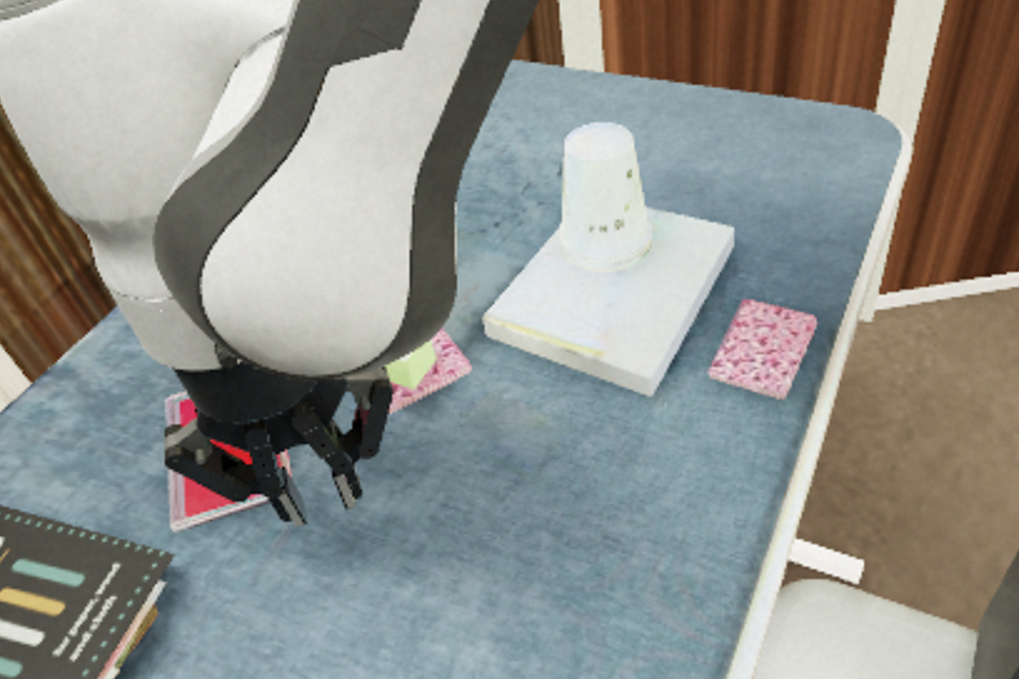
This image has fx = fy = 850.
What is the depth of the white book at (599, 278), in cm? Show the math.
Actual size ≈ 15.1 cm
Opposite edges: (534, 254), (696, 314)
Size in the image = sqrt((696 - 534)^2 + (314 - 254)^2) = 173 px
Depth = focal length * actual size / size in the image = 850 * 15.1 / 173 = 74.2 cm
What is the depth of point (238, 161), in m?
0.251
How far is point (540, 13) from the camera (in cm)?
135.9
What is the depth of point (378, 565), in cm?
56.7
